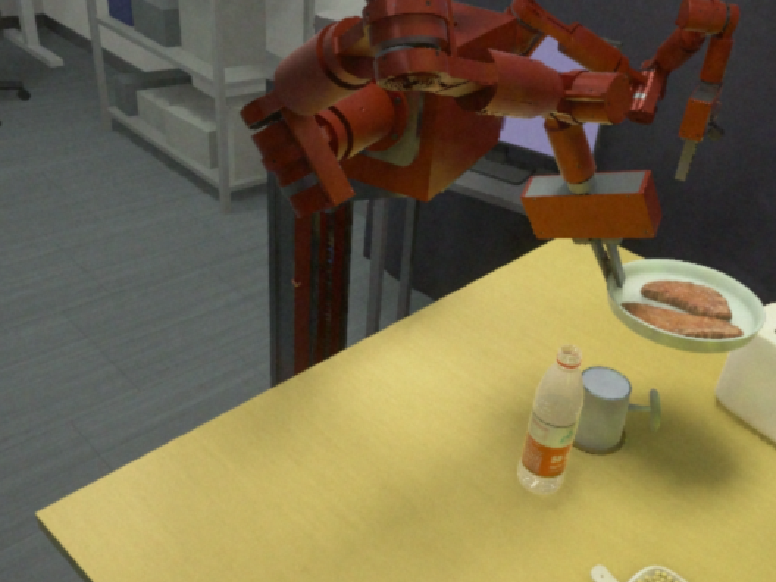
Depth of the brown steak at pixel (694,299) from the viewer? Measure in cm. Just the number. 105.0
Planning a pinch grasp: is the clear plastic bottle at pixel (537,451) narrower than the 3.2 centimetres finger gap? no
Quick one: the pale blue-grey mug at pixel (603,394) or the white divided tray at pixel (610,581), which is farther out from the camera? pale blue-grey mug
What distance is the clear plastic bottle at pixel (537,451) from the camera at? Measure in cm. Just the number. 100.1
